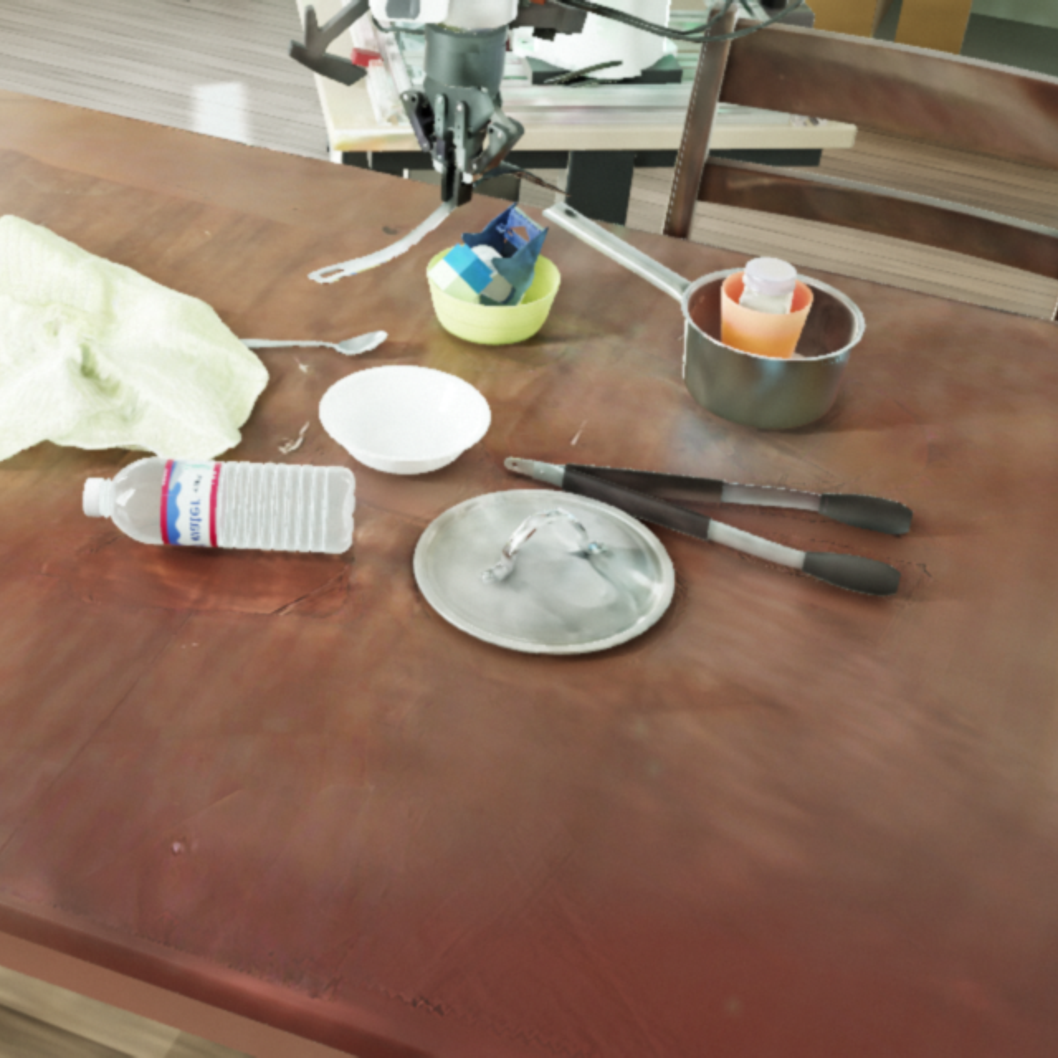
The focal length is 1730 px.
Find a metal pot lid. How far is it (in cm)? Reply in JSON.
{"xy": [574, 571], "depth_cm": 127.0}
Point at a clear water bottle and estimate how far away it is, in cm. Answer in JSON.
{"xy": [250, 491], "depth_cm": 124.8}
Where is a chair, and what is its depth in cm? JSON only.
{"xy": [996, 104], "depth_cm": 164.5}
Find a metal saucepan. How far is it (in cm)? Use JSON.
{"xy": [792, 387], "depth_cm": 141.7}
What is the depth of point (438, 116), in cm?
158.6
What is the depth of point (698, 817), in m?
1.097
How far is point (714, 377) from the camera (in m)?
1.435
